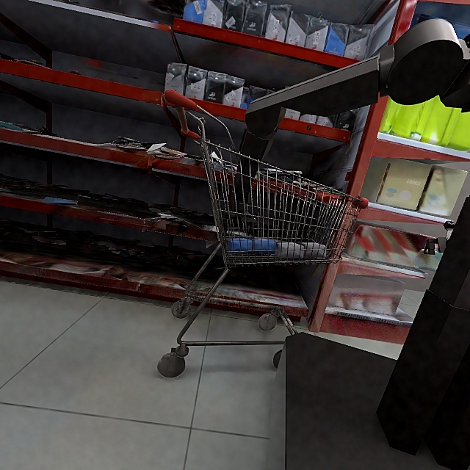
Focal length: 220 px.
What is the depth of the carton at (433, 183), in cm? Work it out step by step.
Actual size ≈ 24.5 cm
Edge pixels: (427, 213), (437, 165)
Apparent size = √((437 − 427)² + (213 − 165)²) = 49 px
Depth = focal length × actual size / apparent size = 220 × 24.5 / 49 = 110.0 cm
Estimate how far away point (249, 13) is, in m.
1.02
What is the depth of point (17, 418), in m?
0.61
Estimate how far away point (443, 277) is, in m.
0.45
